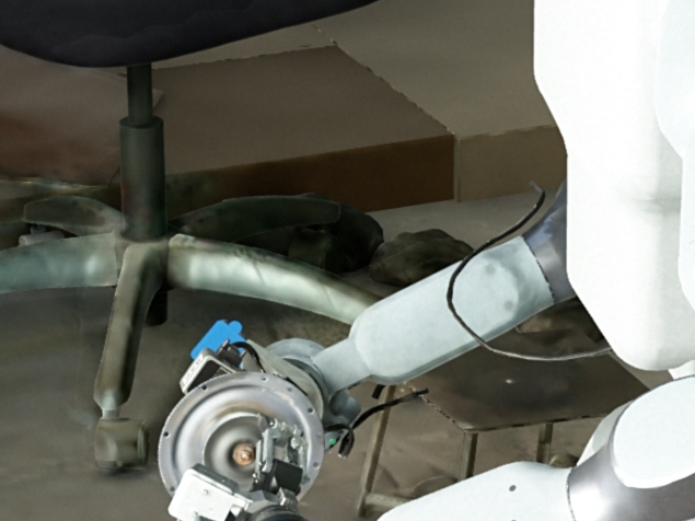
(1) I want to know how far the surface at 169,69 is from the camera. In cm, please.
Solution: 481 cm from the camera.
(2) Seen from the camera, which is farther off, the surface at 601,345 or the surface at 655,431?
Solution: The surface at 601,345, it's more distant.
(3) how far apart the surface at 321,309 and the surface at 118,188
In cm, please.
Solution: About 48 cm apart.
(4) How do the surface at 500,451 and the surface at 172,163 compare, which is closer to the camera?
Solution: Pretty sure it's the surface at 500,451.
(5) How far is the surface at 321,309 from where the picture was taken in cm?
Solution: The camera is 401 cm from the surface at 321,309.
(6) Please estimate how far the surface at 169,69 lies from the surface at 601,345. In cm, please.
Solution: My estimate is 92 cm.
